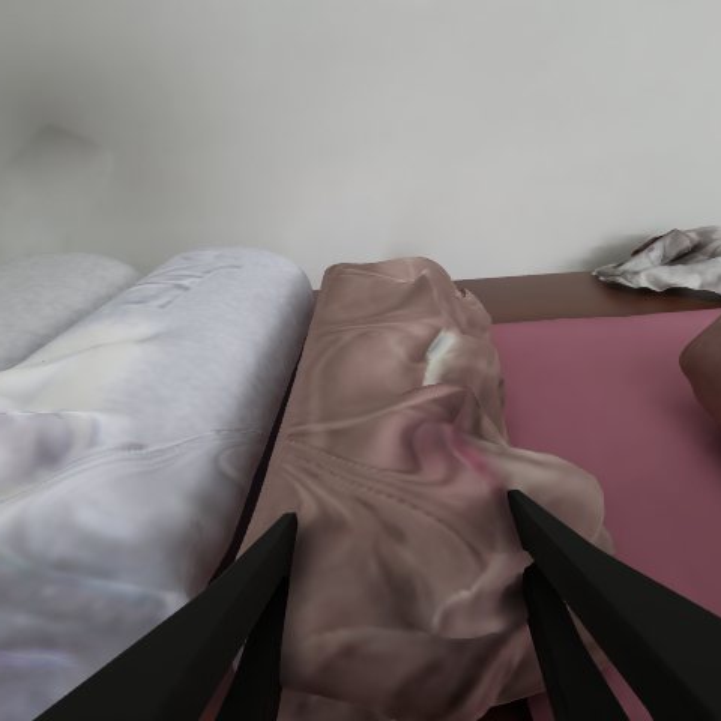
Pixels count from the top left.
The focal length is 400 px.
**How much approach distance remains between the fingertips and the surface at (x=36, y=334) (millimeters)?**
about 146 mm

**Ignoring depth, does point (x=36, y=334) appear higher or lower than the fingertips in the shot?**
higher

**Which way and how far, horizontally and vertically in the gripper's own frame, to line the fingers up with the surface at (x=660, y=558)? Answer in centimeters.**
11.3 cm to the right / 6.5 cm down

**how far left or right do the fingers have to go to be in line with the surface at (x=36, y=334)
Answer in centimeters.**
20.5 cm to the left

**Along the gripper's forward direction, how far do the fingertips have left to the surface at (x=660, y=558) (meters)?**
about 0.035 m

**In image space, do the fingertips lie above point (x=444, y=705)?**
yes

